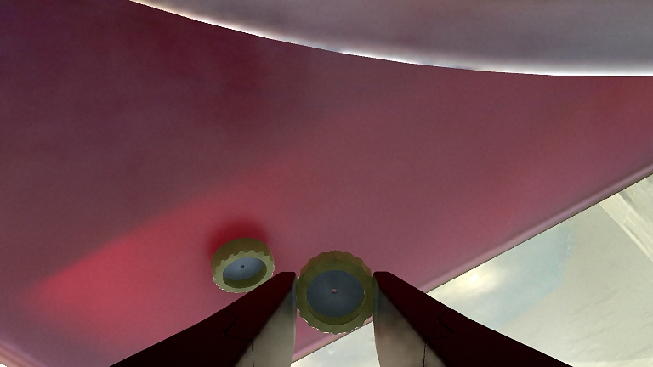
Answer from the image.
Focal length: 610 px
Camera distance of the yellow ring cap @ [325, 258]? Tell me briefly.
Answer:
Relative to the camera, the yellow ring cap @ [325, 258] sits at a depth of 153 millimetres.
Camera distance of point [215, 258]? Tell me briefly.
Answer:
Point [215, 258] sits 201 millimetres from the camera.
depth of point [637, 60]
Tell me briefly.
Answer:
Looking through the camera, point [637, 60] is about 73 millimetres away.
Can you tell how far point [392, 346] is from the camera? Tell me briefly.
Answer:
Relative to the camera, point [392, 346] sits at a depth of 129 millimetres.
What's the depth to point [277, 347]? Tell me briefly.
Answer:
The estimated depth of point [277, 347] from the camera is 126 millimetres.
Camera-to-point [263, 270] range? Tell me briefly.
Answer:
The distance from the camera to point [263, 270] is 210 millimetres.
